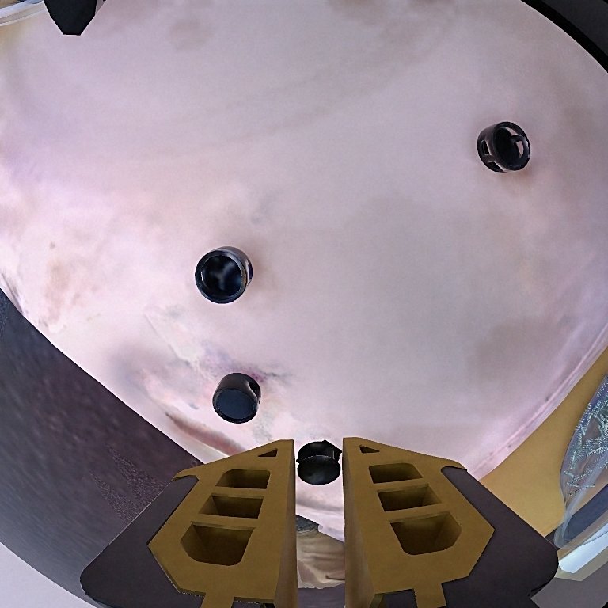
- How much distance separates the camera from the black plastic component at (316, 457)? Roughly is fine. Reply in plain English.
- I'd say 8 cm.
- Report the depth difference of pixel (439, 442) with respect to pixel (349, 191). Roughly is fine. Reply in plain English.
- 3 cm farther.
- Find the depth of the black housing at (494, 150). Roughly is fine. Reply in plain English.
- That's 7 cm.
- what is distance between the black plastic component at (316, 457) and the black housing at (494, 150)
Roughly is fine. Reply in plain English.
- 10 cm
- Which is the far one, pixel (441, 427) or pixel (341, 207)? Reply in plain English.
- Probably pixel (441, 427).
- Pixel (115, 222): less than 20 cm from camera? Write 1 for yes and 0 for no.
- 1
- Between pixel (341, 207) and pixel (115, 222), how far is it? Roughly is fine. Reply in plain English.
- roughly 8 cm
